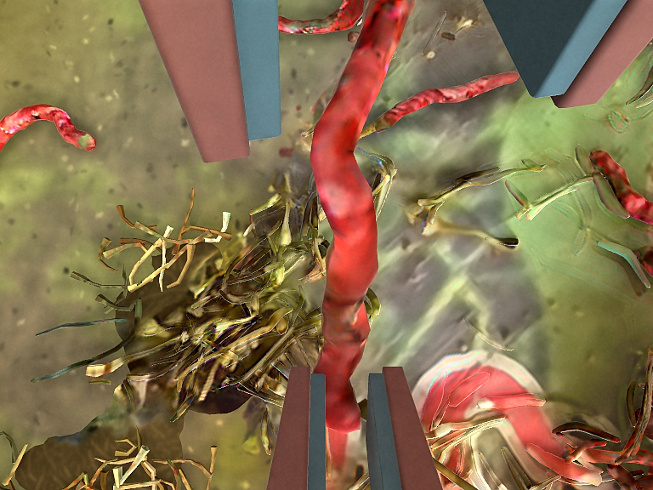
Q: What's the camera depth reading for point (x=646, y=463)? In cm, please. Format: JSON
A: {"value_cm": 22.6}
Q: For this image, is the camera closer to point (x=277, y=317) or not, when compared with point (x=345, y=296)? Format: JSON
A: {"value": false}
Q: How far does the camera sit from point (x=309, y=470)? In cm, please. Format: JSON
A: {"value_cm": 8.9}
